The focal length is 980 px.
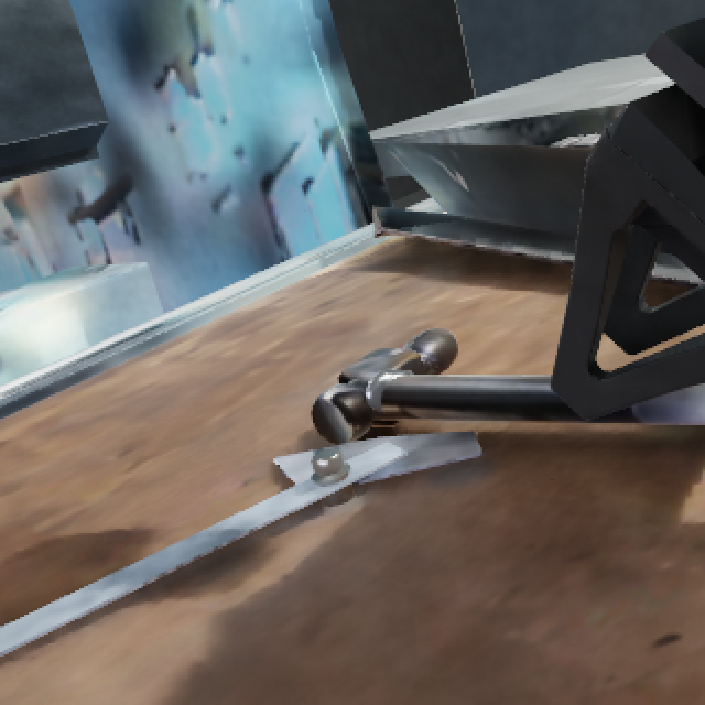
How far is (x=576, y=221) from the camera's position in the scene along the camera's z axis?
0.529 m

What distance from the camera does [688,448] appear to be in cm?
26.7

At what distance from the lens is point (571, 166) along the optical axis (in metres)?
0.499

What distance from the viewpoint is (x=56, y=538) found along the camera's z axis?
32.9 cm

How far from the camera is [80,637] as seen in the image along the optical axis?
0.263 metres

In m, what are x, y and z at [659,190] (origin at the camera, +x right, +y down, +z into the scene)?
(0.066, -0.035, 0.202)

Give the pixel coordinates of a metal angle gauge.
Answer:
(384, 454)

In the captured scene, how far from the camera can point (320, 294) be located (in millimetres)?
565

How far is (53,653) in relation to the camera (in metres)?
0.260

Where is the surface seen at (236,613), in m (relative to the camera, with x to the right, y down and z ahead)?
(-0.027, 0.064, 0.252)

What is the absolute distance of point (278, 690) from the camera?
8.50 inches
